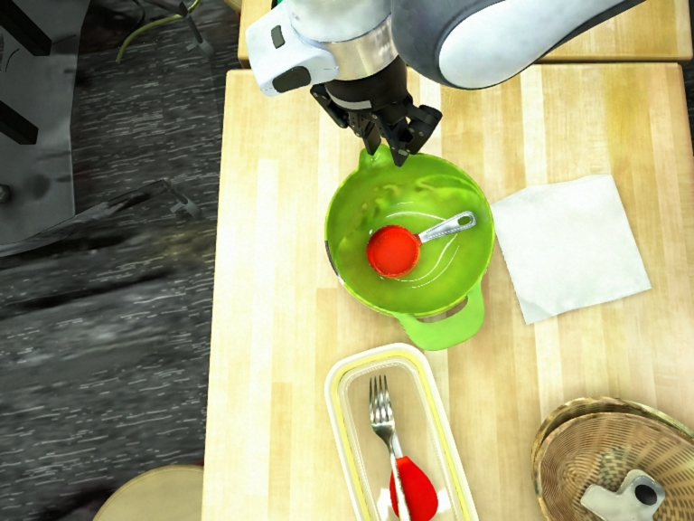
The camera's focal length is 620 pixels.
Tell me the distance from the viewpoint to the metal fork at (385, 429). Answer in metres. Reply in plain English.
By my estimate, the metal fork at (385, 429) is 0.696 metres from the camera.
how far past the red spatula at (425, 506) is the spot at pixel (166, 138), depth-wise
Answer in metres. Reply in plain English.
The extra depth of the spot at pixel (166, 138) over the red spatula at (425, 506) is 1.188 metres.
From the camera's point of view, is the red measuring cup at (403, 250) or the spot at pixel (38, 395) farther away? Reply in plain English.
Comparing the red measuring cup at (403, 250) and the spot at pixel (38, 395), the more distant object is the spot at pixel (38, 395).
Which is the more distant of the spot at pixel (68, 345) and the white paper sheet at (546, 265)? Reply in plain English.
Given the spot at pixel (68, 345) and the white paper sheet at (546, 265), the farther one from the lens is the spot at pixel (68, 345).
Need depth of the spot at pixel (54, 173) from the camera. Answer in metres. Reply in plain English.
The spot at pixel (54, 173) is at a depth of 1.608 metres.
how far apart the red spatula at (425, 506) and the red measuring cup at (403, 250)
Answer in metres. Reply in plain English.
A straight line from the red spatula at (425, 506) to the red measuring cup at (403, 250) would be 0.294 metres long.
